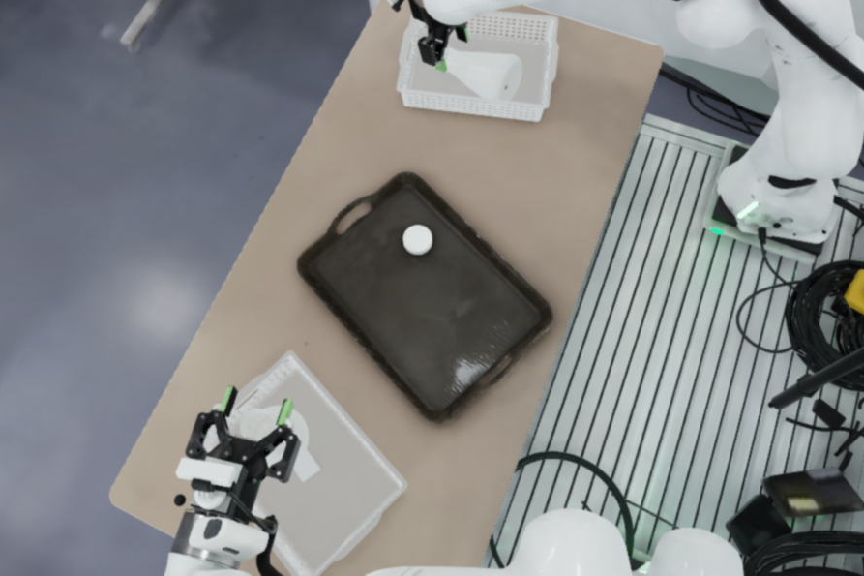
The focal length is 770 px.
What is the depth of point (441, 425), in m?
1.28
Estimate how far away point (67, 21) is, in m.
2.86
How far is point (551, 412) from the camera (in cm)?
141.6
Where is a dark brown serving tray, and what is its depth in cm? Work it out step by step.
Pixel: (456, 328)
Endpoints: (365, 350), (480, 236)
Span in the image = sqrt((480 - 365)^2 + (350 - 236)^2) = 162 px
True span ≈ 28.9 cm
Distance from the camera = focal length * true span / span in the image = 770 * 28.9 / 162 = 137.4 cm
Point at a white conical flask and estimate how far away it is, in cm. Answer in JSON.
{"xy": [487, 75], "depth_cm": 145.1}
